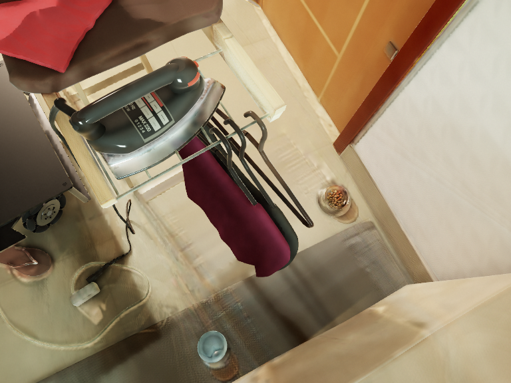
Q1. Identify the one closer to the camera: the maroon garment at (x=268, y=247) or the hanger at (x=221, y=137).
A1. hanger

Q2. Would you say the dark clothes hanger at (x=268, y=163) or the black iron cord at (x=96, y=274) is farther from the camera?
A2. black iron cord

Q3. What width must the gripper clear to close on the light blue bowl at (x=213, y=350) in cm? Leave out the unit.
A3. 10.4

